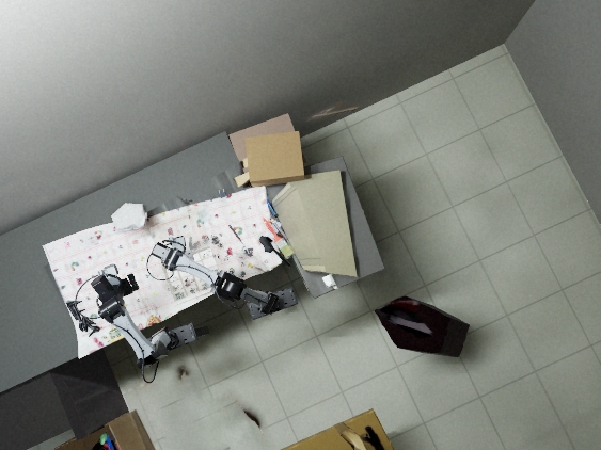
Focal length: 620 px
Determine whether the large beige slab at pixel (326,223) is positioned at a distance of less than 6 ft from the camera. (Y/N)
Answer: N
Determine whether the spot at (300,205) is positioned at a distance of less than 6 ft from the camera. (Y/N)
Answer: N
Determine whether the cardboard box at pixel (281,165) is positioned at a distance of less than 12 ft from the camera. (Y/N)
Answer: Y
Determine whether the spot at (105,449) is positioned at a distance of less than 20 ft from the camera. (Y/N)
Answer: Y
